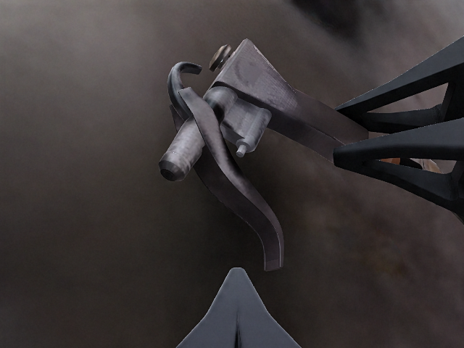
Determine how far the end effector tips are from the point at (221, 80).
It measures 0.086m.

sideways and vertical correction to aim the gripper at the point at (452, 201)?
Needs 0.112m right and 0.001m up to point at the point at (452, 201).

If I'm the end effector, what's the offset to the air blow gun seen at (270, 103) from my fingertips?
Should be 0.016m right, 0.049m up and 0.068m forward.

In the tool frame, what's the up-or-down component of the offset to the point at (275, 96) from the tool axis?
I'd say 0.052m up.

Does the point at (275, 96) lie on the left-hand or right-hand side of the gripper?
My answer: right.

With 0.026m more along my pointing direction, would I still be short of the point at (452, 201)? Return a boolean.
true

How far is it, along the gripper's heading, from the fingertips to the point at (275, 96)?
0.074m in the pointing direction.

